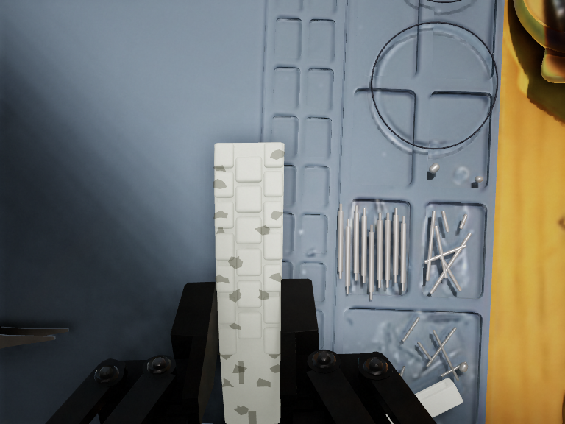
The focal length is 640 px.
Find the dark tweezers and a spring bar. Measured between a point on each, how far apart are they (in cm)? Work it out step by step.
Dark tweezers: pixel (18, 333), depth ≈ 17.0 cm
Spring bar: pixel (346, 273), depth ≈ 16.9 cm
Gap across the image ≈ 8.9 cm
Depth gap = 17.0 - 16.9 = 0.1 cm
Straight-line distance = √(gap across the image² + depth gap²) = √(8.9² + 0.1²) = 8.9 cm
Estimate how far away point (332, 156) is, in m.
0.17
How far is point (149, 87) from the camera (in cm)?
17.0
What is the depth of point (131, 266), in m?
0.17
